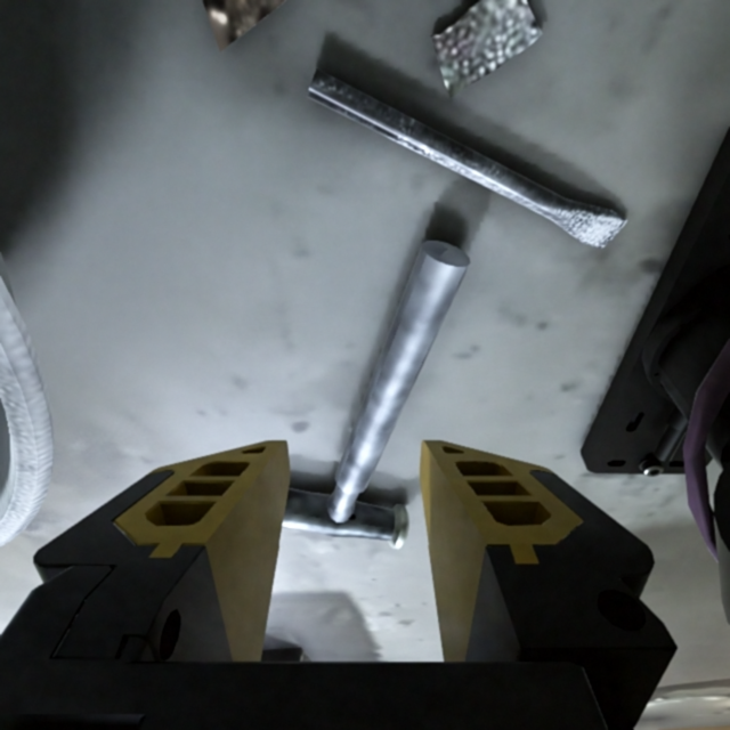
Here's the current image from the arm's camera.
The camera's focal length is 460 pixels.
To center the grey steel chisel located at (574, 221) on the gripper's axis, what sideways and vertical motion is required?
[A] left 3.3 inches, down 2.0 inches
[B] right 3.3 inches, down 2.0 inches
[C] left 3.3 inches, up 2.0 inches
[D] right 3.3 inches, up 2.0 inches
D

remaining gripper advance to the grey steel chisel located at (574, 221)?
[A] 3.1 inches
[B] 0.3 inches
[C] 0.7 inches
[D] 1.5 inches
A

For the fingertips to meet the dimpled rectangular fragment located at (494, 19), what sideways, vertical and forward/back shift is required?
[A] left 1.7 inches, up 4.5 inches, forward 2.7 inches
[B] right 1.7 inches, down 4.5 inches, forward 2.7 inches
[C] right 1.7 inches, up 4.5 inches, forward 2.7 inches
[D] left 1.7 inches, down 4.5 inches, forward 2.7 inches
C

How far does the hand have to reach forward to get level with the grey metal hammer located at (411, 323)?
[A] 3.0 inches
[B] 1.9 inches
A

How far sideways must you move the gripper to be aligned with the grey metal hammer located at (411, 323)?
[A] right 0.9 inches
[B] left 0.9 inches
A

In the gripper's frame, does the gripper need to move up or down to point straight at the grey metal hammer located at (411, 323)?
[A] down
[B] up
B

